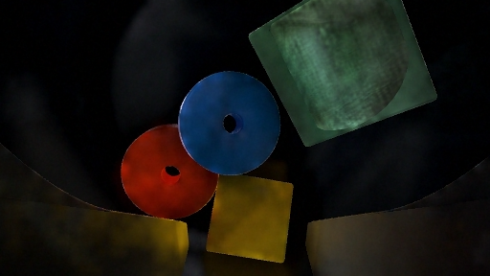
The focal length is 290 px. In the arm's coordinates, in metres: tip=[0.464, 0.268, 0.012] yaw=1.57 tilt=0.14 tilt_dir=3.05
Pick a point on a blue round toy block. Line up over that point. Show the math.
Blue round toy block: pixel (255, 108)
Where the gripper would land: (247, 223)
Gap right in the image ≈ 0.002 m
Gap up in the image ≈ 0.048 m
Image right, in the arm's axes = (cos(yaw), sin(yaw)) = (cos(1.57), sin(1.57)) = (0.001, 1.000)
Image up, in the arm's axes = (-sin(yaw), cos(yaw)) = (-1.000, 0.001)
Move = gap right × image right + gap up × image up = 0.002 × (0.001, 1.000) + 0.048 × (-1.000, 0.001) = (-0.048, 0.002) m
Target = tip + move = (0.464, 0.268) + (-0.048, 0.002) = (0.416, 0.270) m
Length of the move = √((-0.048)² + 0.002²) = 0.048 m
Already lined up (within 0.02 m)? 0.048 ≥ 0.02, so no
